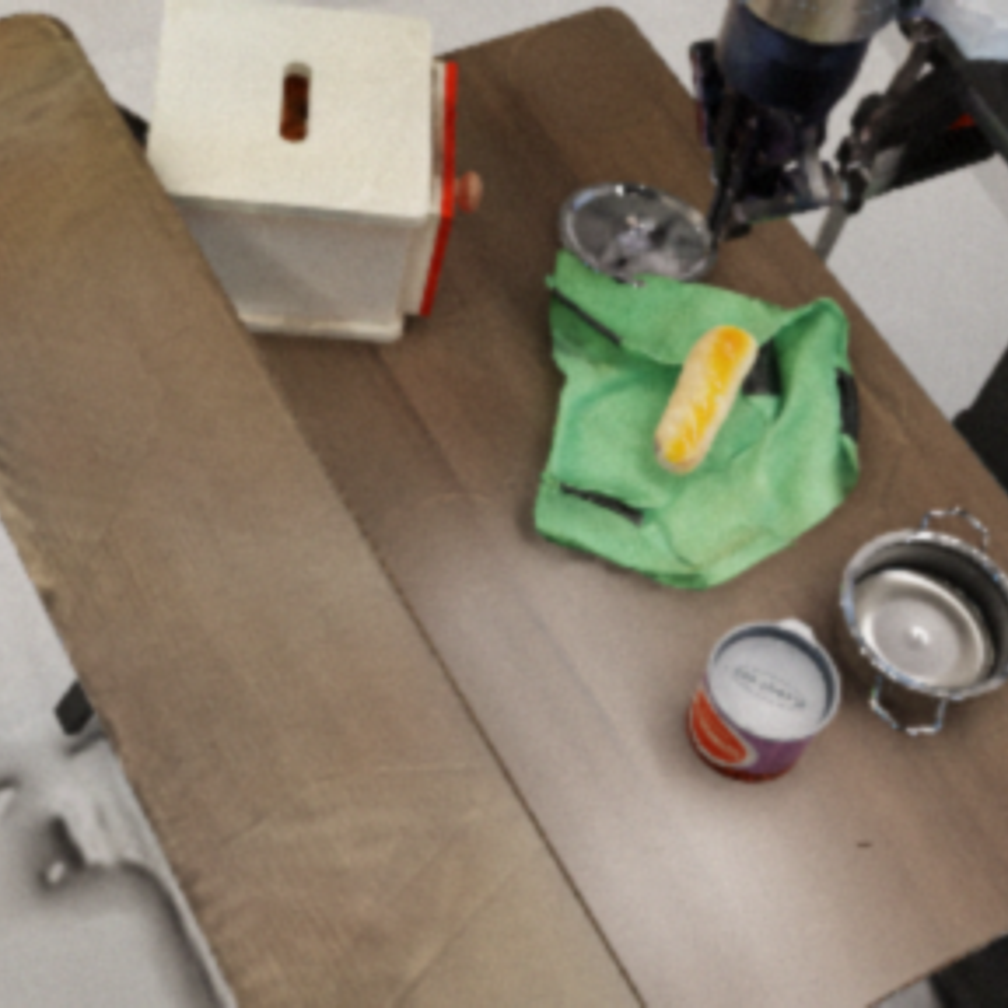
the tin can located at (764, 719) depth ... 934 mm.
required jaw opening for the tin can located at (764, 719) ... 84 mm.
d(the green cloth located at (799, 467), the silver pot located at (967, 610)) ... 120 mm.
